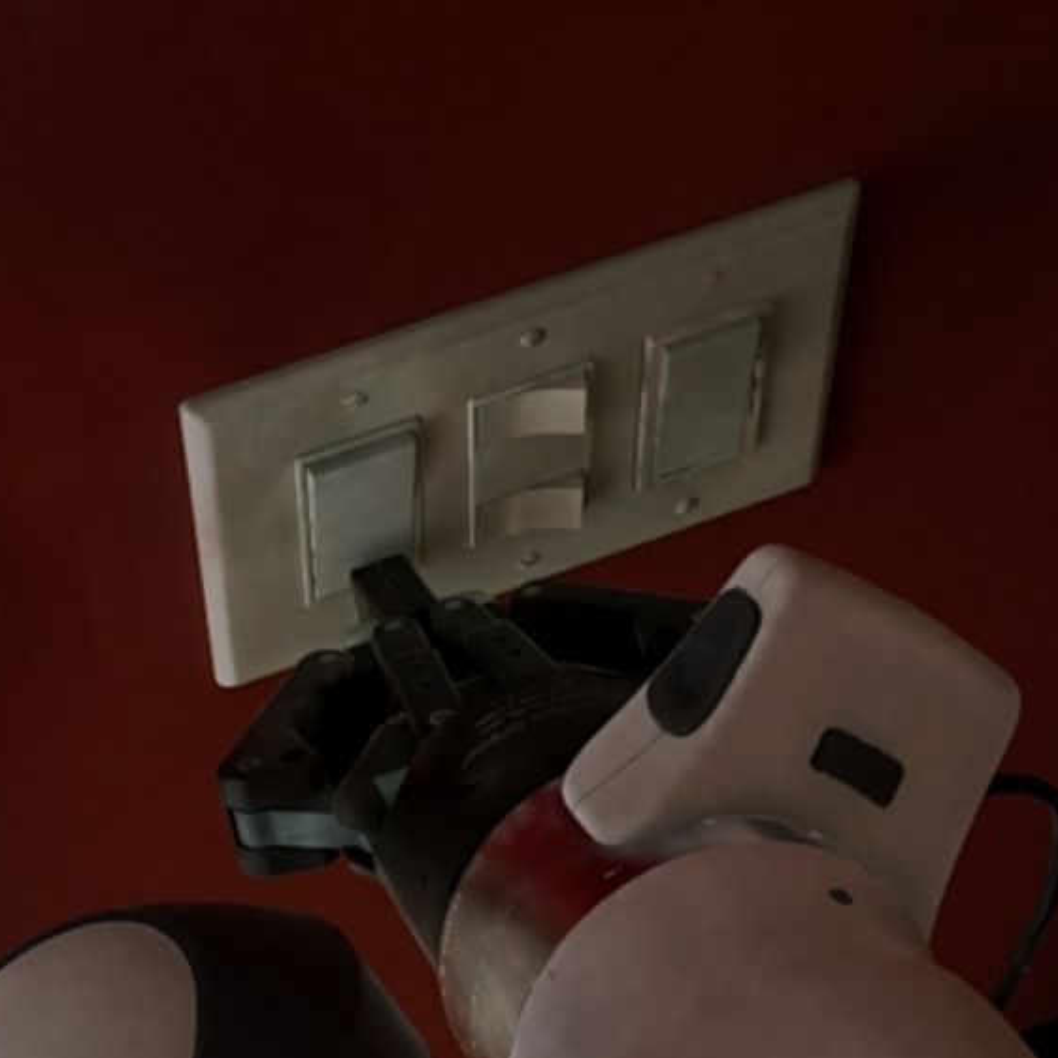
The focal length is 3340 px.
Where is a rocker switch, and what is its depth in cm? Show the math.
Pixel: (495, 517)
Opposite edges: (479, 514), (582, 498)
Size in the image = √((582 − 479)² + (514 − 498)²) = 104 px
Physical size ≈ 2.7 cm
Depth = focal length × physical size ÷ size in the image = 3340 × 2.7 ÷ 104 = 86.7 cm
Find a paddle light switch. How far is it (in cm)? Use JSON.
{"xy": [693, 427], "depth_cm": 84.5}
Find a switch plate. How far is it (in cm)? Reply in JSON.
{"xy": [227, 472], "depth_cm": 78.7}
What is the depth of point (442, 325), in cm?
77.7
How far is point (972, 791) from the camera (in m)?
0.663
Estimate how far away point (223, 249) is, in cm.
72.7
